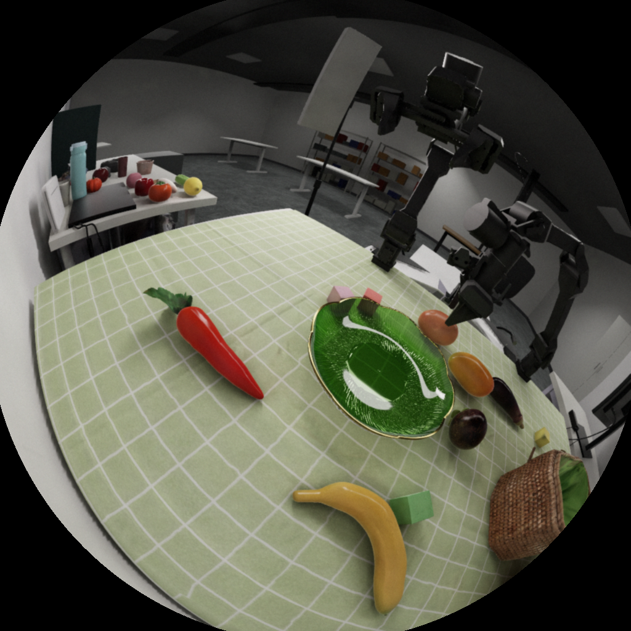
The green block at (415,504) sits 6 inches from the camera.
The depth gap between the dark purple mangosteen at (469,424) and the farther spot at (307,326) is 5 inches.
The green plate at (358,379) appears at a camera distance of 12 inches.
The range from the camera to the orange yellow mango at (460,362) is 14 inches.
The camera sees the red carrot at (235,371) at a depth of 9 inches.
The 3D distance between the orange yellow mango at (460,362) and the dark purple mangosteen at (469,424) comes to 6 inches.
